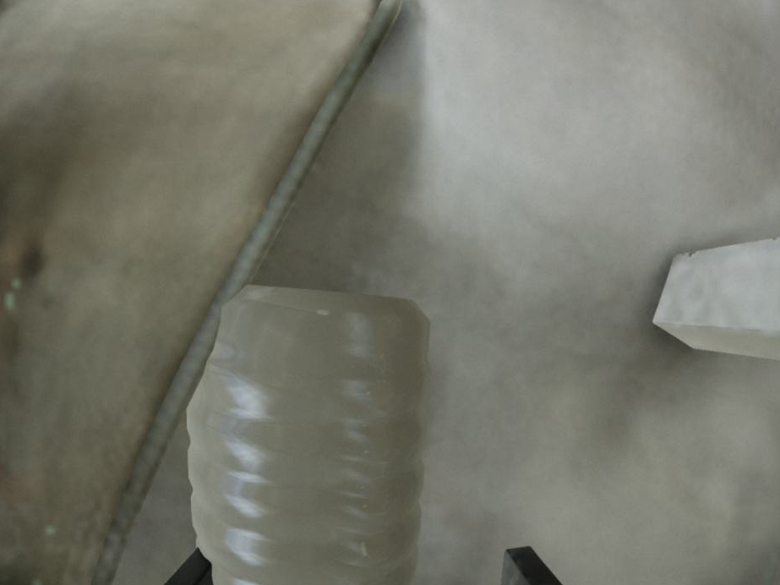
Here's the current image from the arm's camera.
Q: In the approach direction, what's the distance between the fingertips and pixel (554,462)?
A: 1.5 in
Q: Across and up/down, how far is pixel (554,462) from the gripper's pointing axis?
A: 2.8 in to the right and 0.7 in up
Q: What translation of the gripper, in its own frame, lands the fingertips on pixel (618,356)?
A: 4.0 in to the right, 2.2 in up and 1.7 in forward
